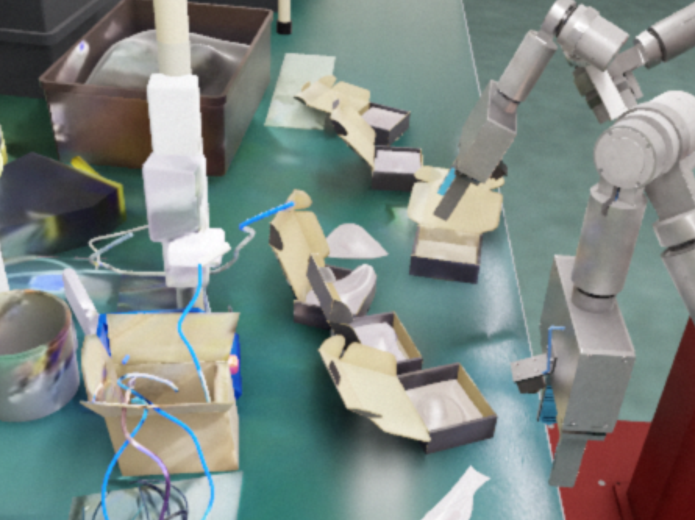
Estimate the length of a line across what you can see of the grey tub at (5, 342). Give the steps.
Actual span ≈ 15.9 cm
Edge pixels: (7, 290), (23, 421)
Span in pixels = √((23 - 7)² + (421 - 290)²) = 132 px
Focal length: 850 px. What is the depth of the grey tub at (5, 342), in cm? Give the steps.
Distance from the camera = focal length × actual span / span in pixels = 850 × 15.9 / 132 = 102.4 cm
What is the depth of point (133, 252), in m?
1.286
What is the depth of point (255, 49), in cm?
161.1
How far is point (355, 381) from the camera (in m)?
0.964
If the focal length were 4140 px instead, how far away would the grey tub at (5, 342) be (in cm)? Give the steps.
Distance from the camera = focal length × actual span / span in pixels = 4140 × 15.9 / 132 = 498.7 cm
